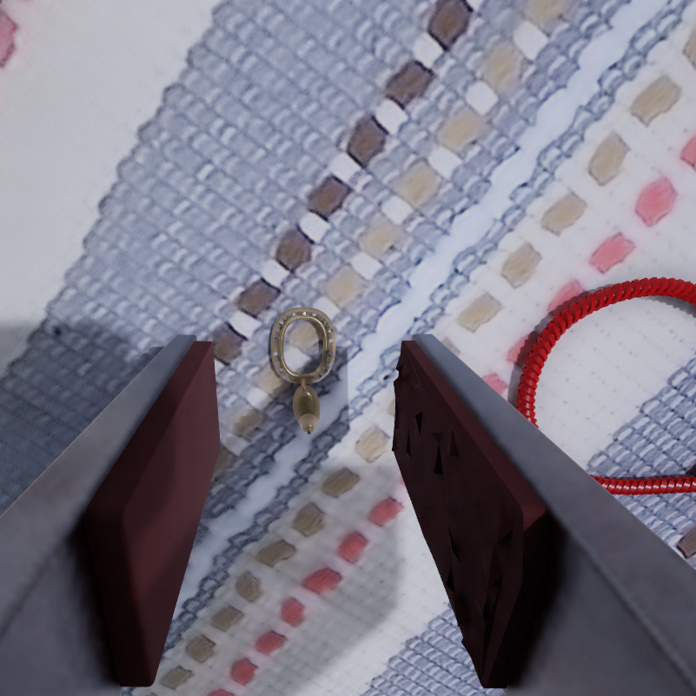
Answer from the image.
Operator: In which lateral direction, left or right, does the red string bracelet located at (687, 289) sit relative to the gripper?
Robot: Right
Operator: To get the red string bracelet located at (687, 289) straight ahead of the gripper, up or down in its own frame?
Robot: Up
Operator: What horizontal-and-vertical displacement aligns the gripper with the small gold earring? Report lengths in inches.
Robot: Right by 0.1 inches, down by 0.6 inches
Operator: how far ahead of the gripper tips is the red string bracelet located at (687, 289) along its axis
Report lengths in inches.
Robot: 0.8 inches
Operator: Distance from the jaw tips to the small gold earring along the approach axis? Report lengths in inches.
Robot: 0.7 inches
